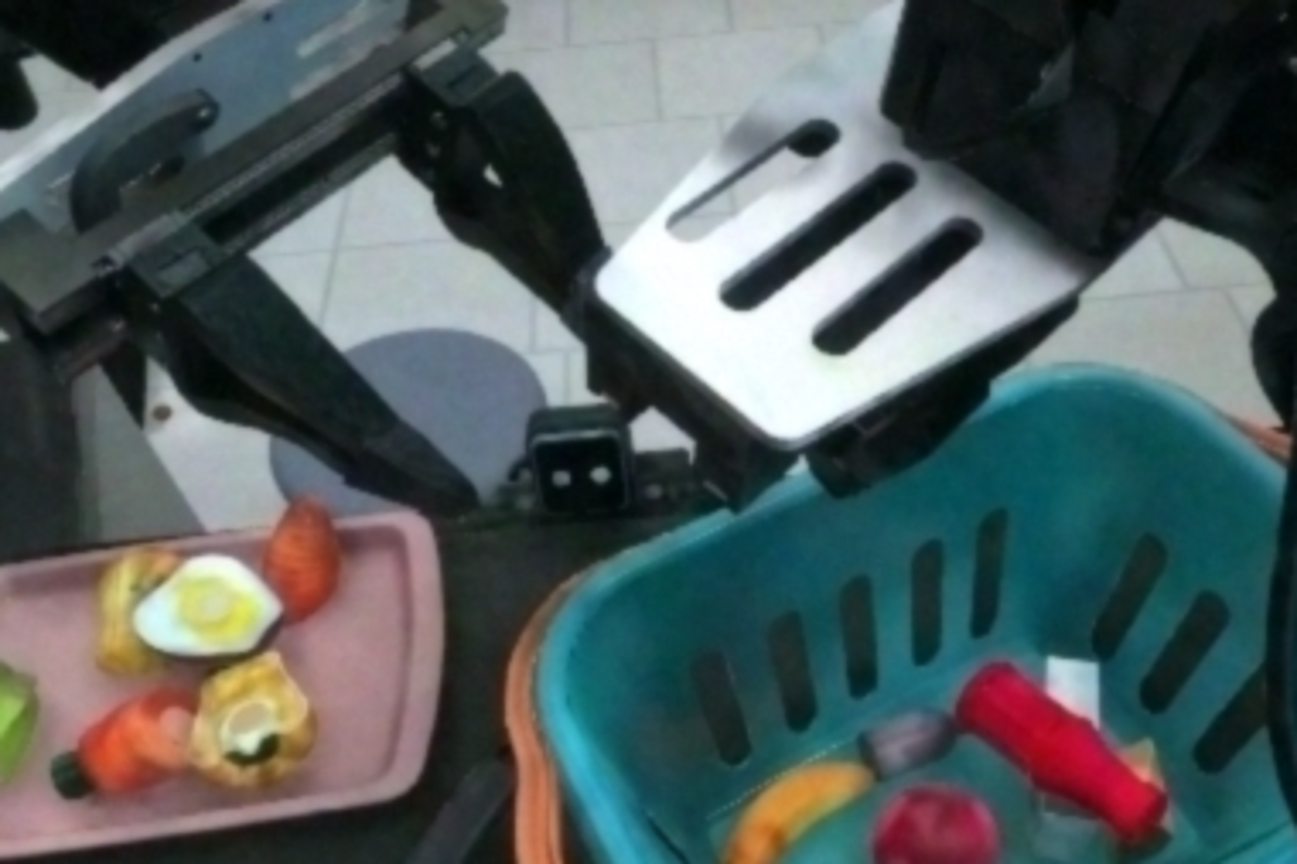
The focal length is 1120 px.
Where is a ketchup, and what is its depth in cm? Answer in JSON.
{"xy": [1104, 780], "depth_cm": 36.8}
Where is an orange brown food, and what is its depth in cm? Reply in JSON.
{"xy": [759, 834], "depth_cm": 41.0}
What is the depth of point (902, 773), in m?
0.433
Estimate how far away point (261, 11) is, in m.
0.259
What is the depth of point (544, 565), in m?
0.521
